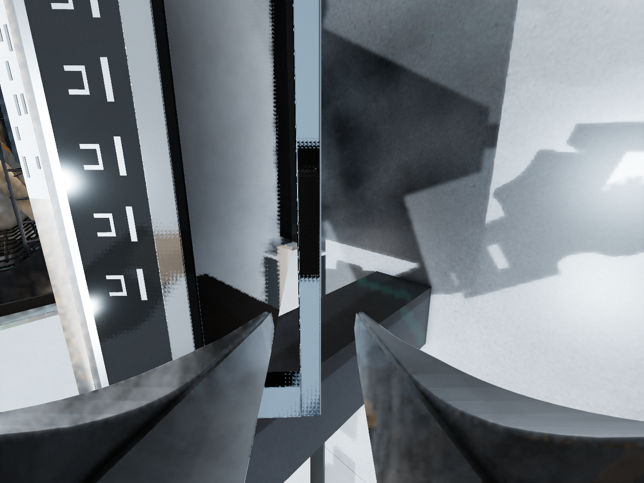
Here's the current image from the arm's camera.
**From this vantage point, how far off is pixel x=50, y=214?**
That's 5.1 inches.

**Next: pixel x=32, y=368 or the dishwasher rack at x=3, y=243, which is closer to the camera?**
Pixel x=32, y=368, I think.

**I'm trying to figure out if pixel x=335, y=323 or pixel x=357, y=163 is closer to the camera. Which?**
It's pixel x=335, y=323.

